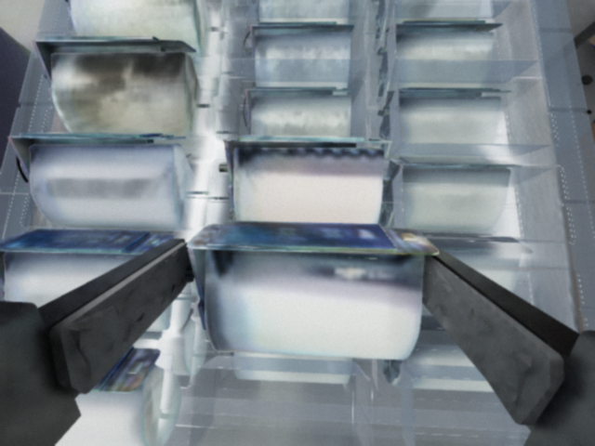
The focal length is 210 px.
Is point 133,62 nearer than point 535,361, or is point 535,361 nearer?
point 535,361

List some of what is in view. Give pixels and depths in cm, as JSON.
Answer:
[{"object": "module", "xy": [113, 185], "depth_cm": 9.7}]

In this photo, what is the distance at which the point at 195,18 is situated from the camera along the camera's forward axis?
0.11 m

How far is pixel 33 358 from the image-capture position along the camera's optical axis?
3.3 centimetres

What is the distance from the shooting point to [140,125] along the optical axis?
110 mm

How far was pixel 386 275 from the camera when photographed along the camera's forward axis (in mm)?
63

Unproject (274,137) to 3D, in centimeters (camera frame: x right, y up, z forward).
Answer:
(-0.9, 3.5, 8.8)

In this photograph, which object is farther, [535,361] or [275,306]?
[275,306]

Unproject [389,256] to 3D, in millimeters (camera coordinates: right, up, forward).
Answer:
(27, -10, 63)

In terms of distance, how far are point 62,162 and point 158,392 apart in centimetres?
11.1

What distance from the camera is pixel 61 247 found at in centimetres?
8.4

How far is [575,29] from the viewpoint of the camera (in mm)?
419

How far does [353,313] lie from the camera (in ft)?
0.21

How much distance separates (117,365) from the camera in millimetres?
82

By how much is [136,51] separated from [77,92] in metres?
0.04

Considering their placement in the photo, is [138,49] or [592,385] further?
[138,49]

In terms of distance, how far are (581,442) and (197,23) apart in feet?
0.61

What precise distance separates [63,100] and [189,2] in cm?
8.1
